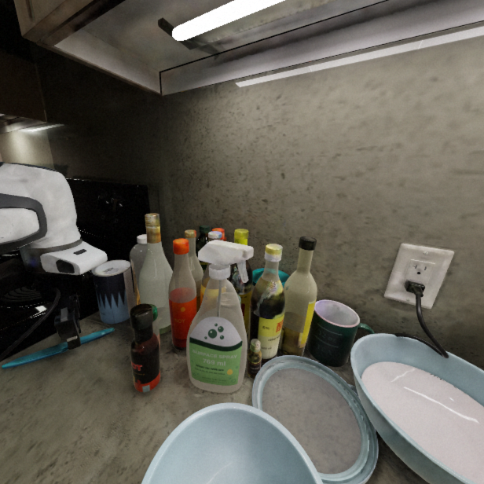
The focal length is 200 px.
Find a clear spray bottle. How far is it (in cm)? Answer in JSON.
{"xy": [224, 356], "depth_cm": 33.0}
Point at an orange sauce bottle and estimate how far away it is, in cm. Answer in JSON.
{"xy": [180, 309], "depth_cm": 40.1}
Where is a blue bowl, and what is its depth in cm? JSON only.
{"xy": [471, 382], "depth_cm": 31.8}
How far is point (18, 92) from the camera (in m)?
0.85
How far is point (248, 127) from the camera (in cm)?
47.5
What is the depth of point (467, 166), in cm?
31.3
